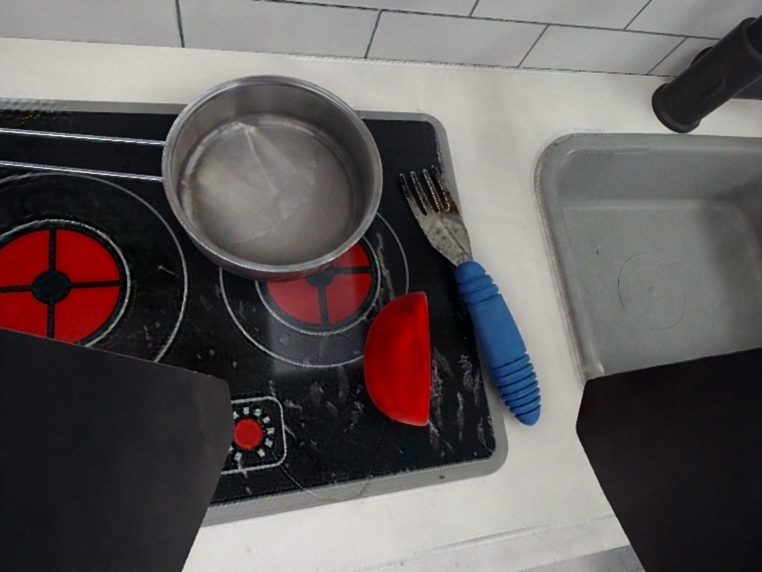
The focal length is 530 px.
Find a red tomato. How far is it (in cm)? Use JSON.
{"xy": [399, 354], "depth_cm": 20.8}
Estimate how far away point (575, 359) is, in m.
0.28
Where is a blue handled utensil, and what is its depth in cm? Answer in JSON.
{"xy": [491, 319], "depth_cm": 25.8}
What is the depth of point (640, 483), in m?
0.07
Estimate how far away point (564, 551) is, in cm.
25.2
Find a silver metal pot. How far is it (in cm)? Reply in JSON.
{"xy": [281, 158], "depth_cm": 26.9}
